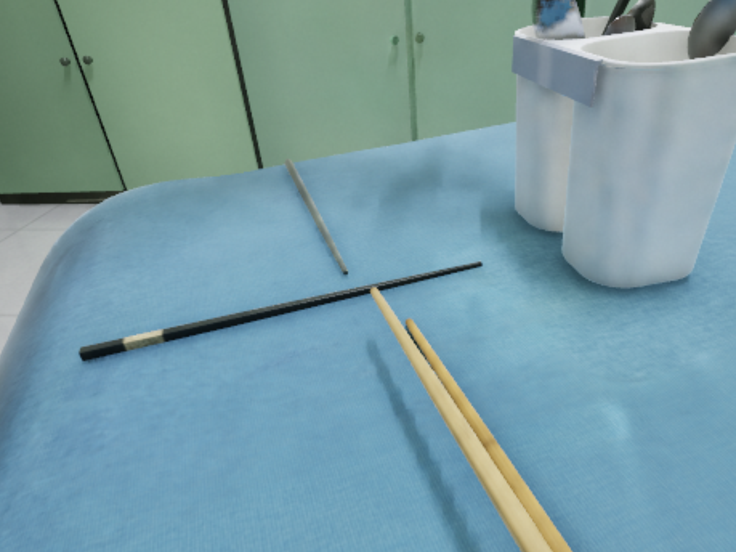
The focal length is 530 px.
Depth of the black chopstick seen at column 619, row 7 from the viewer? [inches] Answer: The black chopstick seen at column 619, row 7 appears at a camera distance of 14.1 inches.
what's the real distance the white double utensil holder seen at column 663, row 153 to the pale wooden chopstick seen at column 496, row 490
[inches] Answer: The white double utensil holder seen at column 663, row 153 and the pale wooden chopstick seen at column 496, row 490 sit about 7.7 inches from each other.
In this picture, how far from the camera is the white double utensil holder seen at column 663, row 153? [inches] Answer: From the viewpoint of this photo, the white double utensil holder seen at column 663, row 153 is 10.3 inches away.
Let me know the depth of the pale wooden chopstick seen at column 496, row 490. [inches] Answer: The image puts the pale wooden chopstick seen at column 496, row 490 at a depth of 6.1 inches.
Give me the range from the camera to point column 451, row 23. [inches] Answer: In this image, the depth of point column 451, row 23 is roughly 58.9 inches.
